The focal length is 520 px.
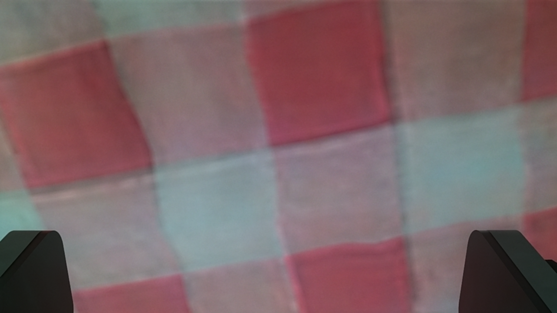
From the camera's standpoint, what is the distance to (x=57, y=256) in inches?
3.56

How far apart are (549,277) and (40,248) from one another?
0.08 m

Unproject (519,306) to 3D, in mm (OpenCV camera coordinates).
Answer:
(34, 21, 73)

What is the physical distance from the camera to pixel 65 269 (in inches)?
3.69

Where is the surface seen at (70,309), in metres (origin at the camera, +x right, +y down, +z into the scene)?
(-0.038, 0.028, 0.096)

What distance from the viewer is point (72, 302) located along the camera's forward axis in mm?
97

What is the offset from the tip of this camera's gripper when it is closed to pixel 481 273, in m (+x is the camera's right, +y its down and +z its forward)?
(0.036, -0.002, -0.009)

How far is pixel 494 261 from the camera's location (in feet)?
0.27

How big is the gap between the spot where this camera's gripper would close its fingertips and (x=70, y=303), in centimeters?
3.6

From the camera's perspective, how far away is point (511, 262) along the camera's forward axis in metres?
0.08

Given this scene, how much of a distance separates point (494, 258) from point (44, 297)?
72 mm

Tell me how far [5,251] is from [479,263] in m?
0.08

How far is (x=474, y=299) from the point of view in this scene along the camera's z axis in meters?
0.09

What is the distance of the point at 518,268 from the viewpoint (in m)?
0.08

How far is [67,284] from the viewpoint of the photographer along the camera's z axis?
0.09 m

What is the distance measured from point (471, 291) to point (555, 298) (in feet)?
0.07

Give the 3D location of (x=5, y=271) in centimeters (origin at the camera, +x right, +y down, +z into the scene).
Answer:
(-4.0, 1.7, 7.6)

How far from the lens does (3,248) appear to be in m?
0.08

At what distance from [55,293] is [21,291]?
12 millimetres

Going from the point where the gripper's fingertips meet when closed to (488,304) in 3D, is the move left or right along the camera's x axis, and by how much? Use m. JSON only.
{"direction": "right", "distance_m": 0.036}
